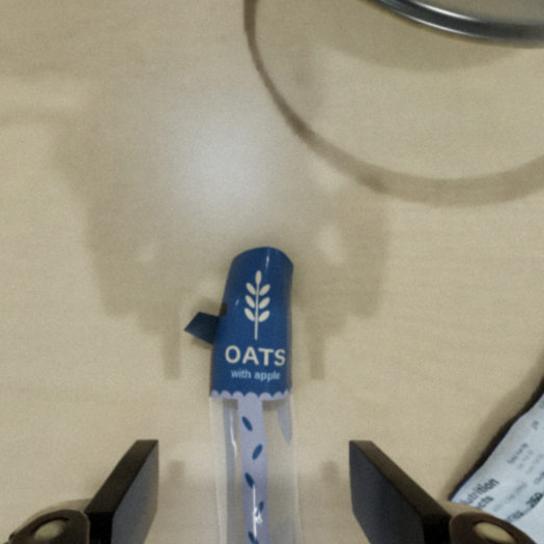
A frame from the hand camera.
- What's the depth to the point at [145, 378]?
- 13.0 cm
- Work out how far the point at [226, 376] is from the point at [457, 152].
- 16.3 cm
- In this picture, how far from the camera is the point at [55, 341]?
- 12.6 cm
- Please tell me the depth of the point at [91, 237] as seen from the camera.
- 13.6 cm
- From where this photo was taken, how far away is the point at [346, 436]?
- 13.9 cm
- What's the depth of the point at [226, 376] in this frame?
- 12.2 cm
